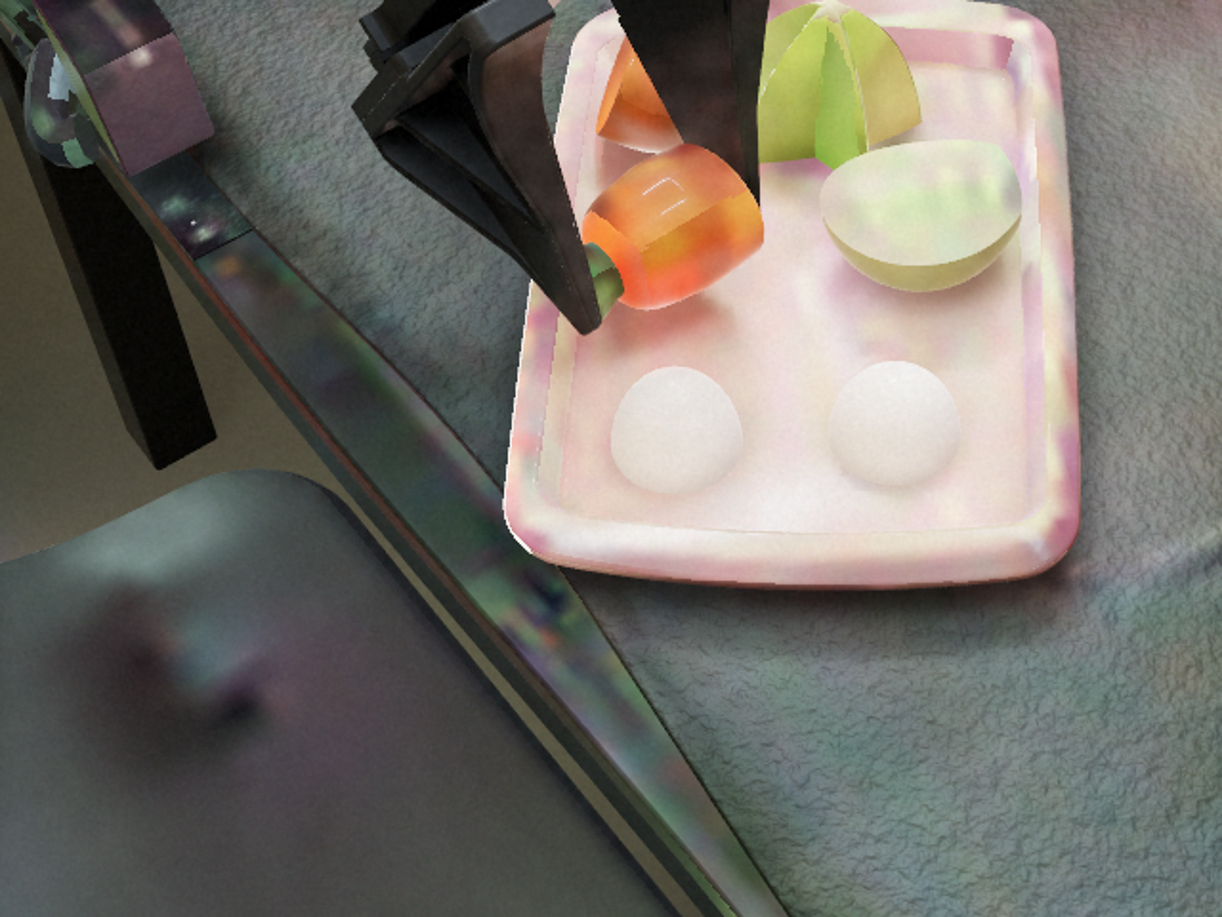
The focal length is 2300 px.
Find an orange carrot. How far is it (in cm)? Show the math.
Location: (650, 234)
Edges: (632, 167), (695, 294)
Apparent size = sqrt((695 - 632)**2 + (294 - 167)**2) = 142 px
Actual size ~ 3.8 cm
Depth = focal length * actual size / apparent size = 2300 * 3.8 / 142 = 61.5 cm
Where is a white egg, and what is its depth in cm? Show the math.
Location: (888, 407)
Edges: (828, 423), (960, 423)
Apparent size = 960 - 828 = 132 px
Actual size ~ 3.5 cm
Depth = focal length * actual size / apparent size = 2300 * 3.5 / 132 = 61.0 cm
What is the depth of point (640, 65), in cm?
67.7
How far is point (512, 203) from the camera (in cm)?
60.0
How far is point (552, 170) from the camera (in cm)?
58.0
